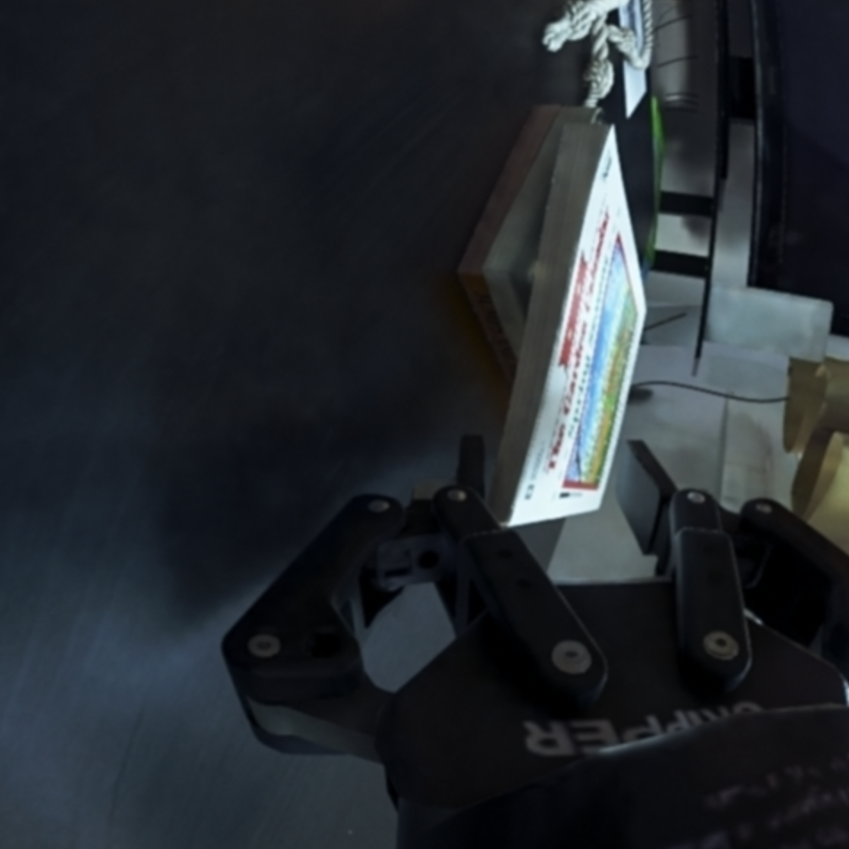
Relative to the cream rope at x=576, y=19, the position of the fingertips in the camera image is lower.
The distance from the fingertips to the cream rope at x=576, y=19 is 21.1cm.
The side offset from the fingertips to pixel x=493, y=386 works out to 1.6cm to the left.
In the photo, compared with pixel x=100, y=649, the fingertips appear higher.
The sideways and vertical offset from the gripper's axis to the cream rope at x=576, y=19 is 2.6cm to the right and 18.3cm up.
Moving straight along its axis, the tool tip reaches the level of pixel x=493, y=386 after 5.8cm.
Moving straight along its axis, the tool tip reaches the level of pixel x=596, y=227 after 2.3cm.
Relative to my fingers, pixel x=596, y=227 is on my right.
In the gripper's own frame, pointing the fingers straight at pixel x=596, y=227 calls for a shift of 1.7cm to the right and 7.6cm up.
